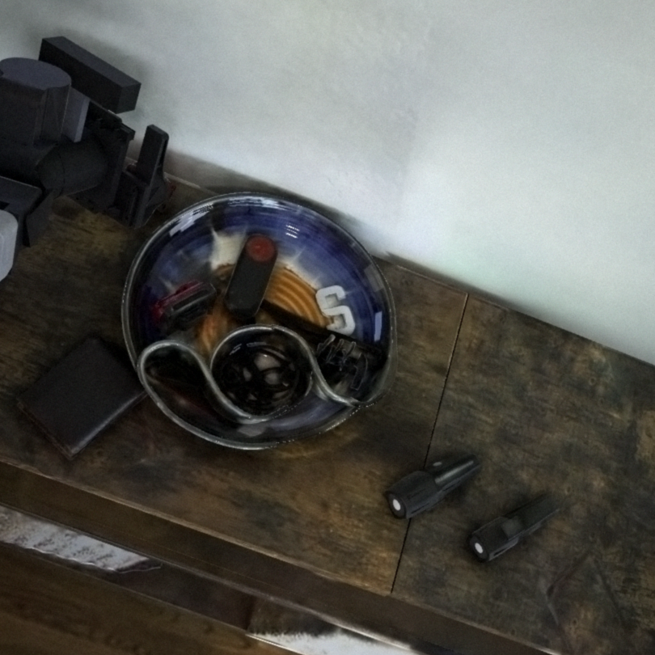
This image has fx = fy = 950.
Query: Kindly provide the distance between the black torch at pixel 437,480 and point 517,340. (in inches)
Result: 8.5 in
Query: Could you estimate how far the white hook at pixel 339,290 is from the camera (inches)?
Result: 39.9 in
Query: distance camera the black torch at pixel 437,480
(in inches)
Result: 36.8 in
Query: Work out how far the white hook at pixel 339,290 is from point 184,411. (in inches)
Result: 8.6 in
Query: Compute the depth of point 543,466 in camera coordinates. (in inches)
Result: 39.7 in
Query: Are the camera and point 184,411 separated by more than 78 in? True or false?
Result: False
